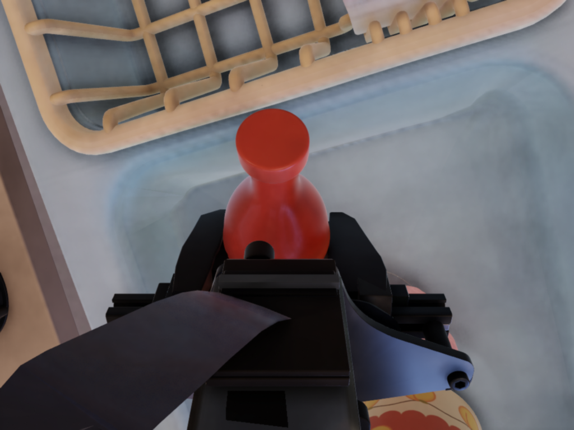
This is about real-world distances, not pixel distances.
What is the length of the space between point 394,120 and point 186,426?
0.158 meters

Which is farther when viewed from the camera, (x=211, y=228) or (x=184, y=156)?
(x=184, y=156)

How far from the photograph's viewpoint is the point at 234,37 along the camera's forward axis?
228 millimetres

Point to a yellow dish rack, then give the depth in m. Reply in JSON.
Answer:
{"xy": [299, 82], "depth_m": 0.163}

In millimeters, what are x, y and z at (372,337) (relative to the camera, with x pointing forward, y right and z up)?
(128, 21, -31)

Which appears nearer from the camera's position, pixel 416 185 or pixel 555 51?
pixel 555 51

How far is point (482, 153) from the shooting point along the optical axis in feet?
0.705

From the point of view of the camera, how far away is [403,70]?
6.42 inches

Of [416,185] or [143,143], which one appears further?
[416,185]

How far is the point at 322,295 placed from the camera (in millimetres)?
99

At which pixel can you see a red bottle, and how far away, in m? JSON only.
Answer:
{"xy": [268, 136], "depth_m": 0.114}

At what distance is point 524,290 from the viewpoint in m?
0.223

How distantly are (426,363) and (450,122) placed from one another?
11.8 cm

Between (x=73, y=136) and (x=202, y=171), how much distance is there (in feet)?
0.183

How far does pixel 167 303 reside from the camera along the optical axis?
0.077m

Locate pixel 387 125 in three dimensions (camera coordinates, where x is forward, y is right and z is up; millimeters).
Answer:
(211, 41, 37)

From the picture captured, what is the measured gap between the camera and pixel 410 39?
152 mm

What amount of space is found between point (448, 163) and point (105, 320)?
0.526 ft

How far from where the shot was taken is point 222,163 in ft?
0.718
